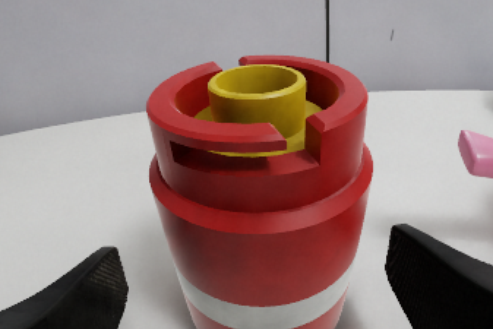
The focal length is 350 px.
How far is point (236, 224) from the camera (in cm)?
8.0
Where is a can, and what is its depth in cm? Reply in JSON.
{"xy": [227, 243], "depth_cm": 8.3}
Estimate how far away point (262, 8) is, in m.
0.294
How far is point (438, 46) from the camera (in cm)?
31.3
